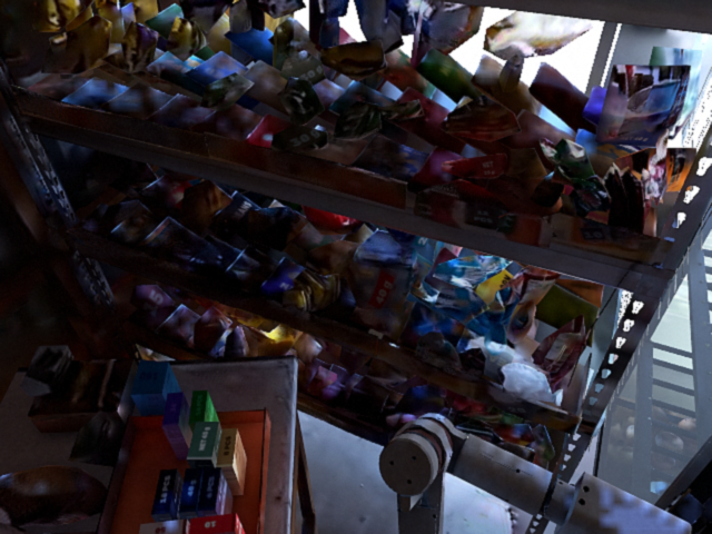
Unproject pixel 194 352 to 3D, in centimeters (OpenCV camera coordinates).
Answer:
(-42.7, 22.4, 146.6)

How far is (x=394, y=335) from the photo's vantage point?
3.431 feet

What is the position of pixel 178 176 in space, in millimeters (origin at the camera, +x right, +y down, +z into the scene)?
(-419, -214, 1314)

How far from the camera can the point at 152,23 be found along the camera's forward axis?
3.761ft

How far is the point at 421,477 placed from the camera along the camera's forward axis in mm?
440

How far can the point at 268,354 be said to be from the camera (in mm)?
1362

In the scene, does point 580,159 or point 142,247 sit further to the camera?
point 142,247

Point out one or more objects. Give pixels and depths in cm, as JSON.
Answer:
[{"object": "shelving rack", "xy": [498, 234], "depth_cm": 75.5}, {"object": "snack packet", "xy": [366, 278], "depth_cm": 105.8}]

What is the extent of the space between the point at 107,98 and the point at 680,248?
973mm

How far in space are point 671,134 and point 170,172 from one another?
1.031m

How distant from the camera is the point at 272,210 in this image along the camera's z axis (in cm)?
113.5

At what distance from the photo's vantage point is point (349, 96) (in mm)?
954

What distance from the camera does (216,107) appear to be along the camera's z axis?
3.163 feet

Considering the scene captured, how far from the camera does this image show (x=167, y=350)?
1.476 m

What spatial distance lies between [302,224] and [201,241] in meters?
0.225

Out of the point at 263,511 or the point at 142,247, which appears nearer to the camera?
the point at 263,511

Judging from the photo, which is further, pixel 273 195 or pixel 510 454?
pixel 273 195

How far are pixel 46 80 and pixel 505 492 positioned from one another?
3.618 feet
